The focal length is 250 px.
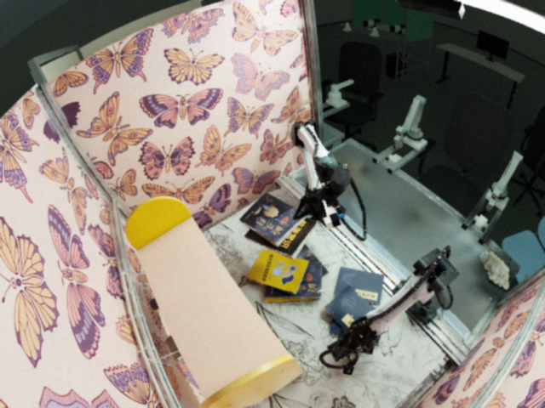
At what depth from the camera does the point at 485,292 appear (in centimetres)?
74.8

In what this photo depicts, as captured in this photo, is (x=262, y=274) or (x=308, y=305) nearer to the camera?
(x=308, y=305)

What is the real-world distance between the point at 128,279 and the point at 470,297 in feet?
4.018

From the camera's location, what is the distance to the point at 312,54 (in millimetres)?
1002

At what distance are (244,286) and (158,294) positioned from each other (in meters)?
0.470

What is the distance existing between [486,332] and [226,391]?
0.949 meters

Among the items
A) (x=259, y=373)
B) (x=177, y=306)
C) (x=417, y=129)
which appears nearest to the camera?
(x=259, y=373)

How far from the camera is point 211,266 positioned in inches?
24.07

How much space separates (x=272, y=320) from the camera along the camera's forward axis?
0.884 meters

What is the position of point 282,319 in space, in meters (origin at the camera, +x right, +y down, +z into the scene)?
(0.036, 0.430, 0.881)

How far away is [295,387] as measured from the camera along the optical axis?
2.309 ft

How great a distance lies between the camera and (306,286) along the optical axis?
910 millimetres

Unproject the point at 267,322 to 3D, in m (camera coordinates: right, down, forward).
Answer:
(-0.017, 0.443, 0.880)

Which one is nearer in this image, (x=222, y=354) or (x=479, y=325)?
(x=222, y=354)

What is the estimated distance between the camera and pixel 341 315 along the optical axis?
0.811 metres

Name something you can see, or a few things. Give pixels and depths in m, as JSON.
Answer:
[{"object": "black book", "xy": [289, 246], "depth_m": 0.743}, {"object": "yellow book", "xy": [278, 274], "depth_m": 0.949}]

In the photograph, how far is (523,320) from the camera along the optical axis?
421mm

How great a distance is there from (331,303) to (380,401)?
0.412 meters
